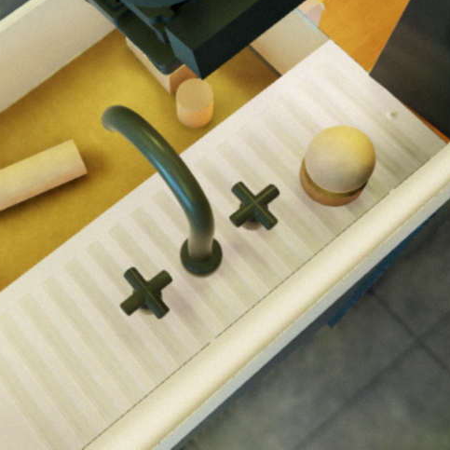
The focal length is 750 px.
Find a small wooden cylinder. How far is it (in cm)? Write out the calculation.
Location: (195, 97)
Opposite edges: (194, 78), (194, 127)
Span in the image = 127 − 78 = 49 px
Actual span ≈ 4.0 cm
Distance from the camera = focal length × actual span ÷ span in the image = 750 × 4.0 ÷ 49 = 61.2 cm
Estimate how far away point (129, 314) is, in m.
0.431
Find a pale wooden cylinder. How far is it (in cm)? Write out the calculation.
Location: (42, 179)
Opposite edges: (19, 162), (33, 196)
Span in the image = √((33 − 19)² + (196 − 162)²) = 37 px
Actual span ≈ 2.9 cm
Distance from the camera = focal length × actual span ÷ span in the image = 750 × 2.9 ÷ 37 = 58.8 cm
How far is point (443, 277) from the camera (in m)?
0.977
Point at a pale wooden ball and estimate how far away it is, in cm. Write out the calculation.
Location: (334, 171)
Opposite edges: (315, 183), (365, 134)
Span in the image = √((365 − 315)² + (183 − 134)²) = 70 px
Actual span ≈ 4.0 cm
Distance from the camera = focal length × actual span ÷ span in the image = 750 × 4.0 ÷ 70 = 42.9 cm
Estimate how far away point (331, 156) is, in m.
0.432
